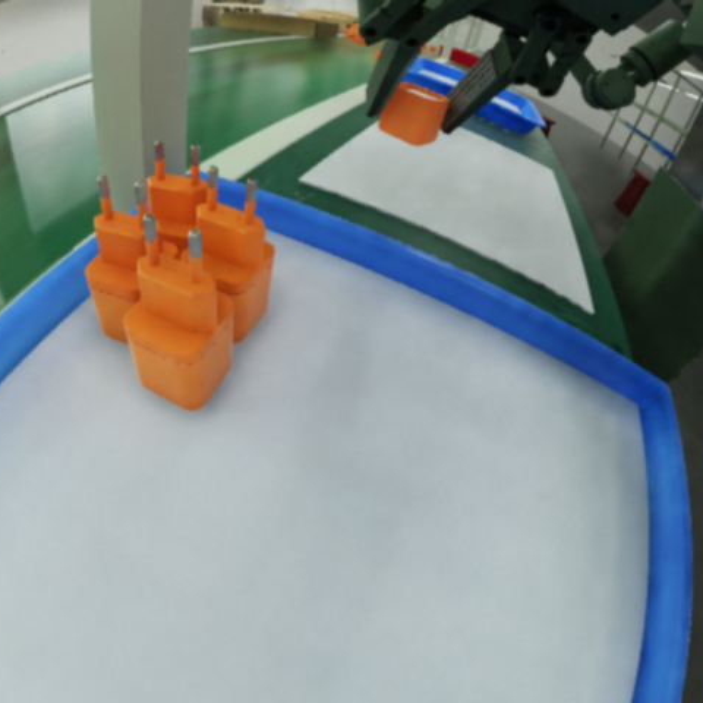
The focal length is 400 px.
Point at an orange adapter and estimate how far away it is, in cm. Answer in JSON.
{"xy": [166, 337], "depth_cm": 12.9}
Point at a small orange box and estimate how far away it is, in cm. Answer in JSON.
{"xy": [422, 126], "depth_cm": 20.5}
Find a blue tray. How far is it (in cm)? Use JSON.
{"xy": [596, 363], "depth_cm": 20.1}
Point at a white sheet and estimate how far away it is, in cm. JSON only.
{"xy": [507, 223], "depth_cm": 33.5}
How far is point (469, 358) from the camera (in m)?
0.200
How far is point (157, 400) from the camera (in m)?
0.156
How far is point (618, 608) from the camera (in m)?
0.117
